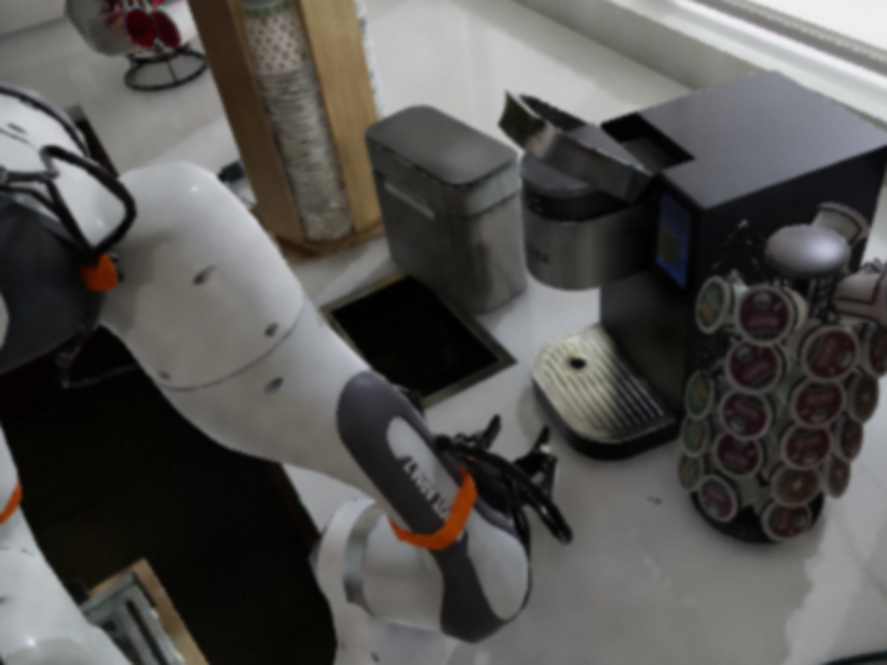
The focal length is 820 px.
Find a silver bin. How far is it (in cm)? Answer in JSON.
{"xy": [456, 225], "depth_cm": 109.0}
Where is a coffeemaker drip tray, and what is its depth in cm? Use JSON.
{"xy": [623, 415], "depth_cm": 97.7}
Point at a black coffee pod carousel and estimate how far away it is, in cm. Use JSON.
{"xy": [804, 246], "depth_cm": 68.4}
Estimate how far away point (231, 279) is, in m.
0.464
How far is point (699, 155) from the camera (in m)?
0.832
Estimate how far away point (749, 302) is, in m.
0.667
